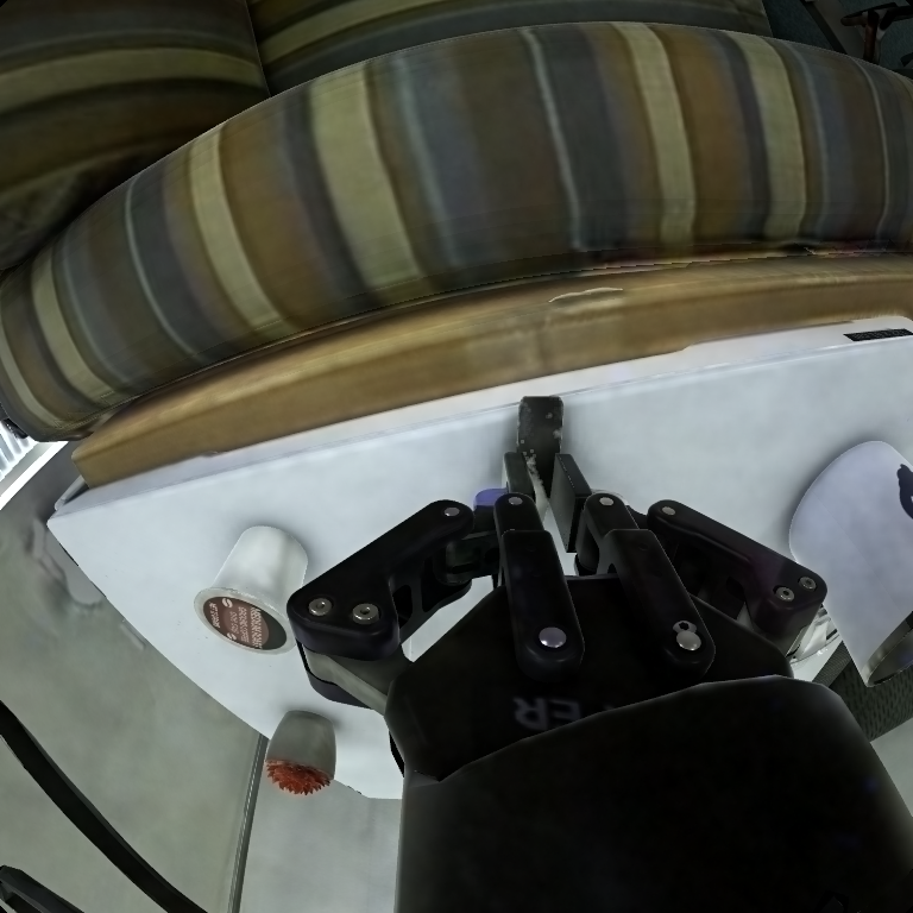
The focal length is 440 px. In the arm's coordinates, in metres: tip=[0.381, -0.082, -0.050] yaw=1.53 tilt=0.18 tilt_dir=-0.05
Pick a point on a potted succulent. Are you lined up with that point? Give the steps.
Potted succulent: pixel (296, 748)
Spot straight below the gripper: (533, 466)
Gap right in the picture: about -0.158 m
Gap up in the picture: about -0.255 m
Picture right, in the arm's axes = (cos(yaw), sin(yaw)) = (cos(1.53), sin(1.53)) = (0.041, 0.999)
Picture up, in the arm's axes = (-sin(yaw), cos(yaw)) = (-0.999, 0.041)
Move = gap right * picture right + gap up * picture up = -0.158 * (0.041, 0.999) + (-0.255) * (-0.999, 0.041) = (0.248, -0.168) m
Target = tip + move = (0.381, -0.082) + (0.248, -0.168) = (0.629, -0.250) m
Distance to move = sqrt(0.248^2 + (-0.168)^2) = 0.300 m
Lined up (within 0.02 m)? 0.300 >= 0.02, so no
